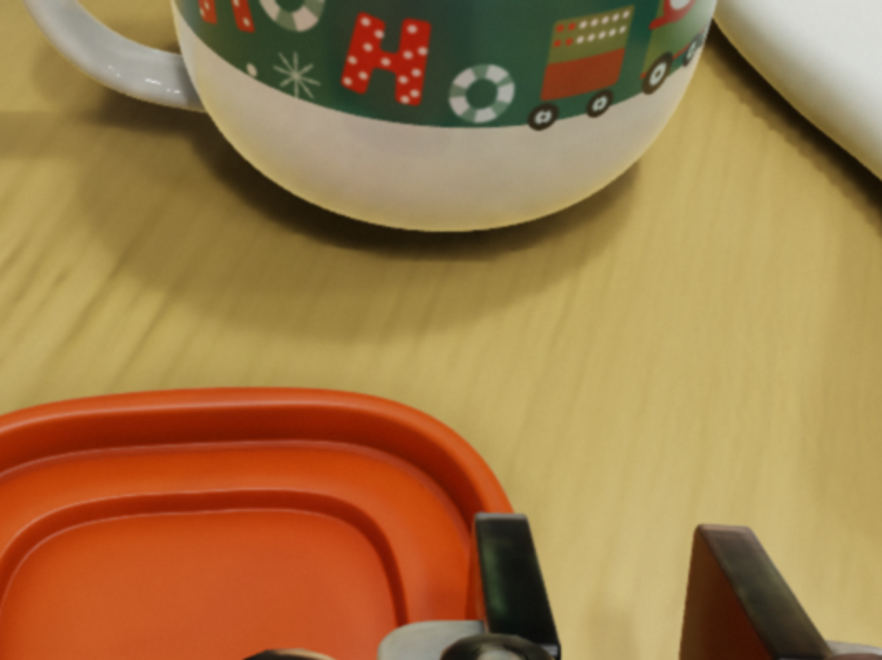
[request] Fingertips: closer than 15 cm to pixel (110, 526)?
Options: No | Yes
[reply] Yes
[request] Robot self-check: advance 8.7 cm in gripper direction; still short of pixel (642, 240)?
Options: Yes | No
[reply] Yes
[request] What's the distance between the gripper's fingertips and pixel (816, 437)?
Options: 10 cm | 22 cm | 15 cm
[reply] 10 cm
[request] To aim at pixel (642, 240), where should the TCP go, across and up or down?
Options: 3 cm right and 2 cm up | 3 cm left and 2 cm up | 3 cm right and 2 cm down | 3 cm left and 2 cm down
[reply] 3 cm right and 2 cm up
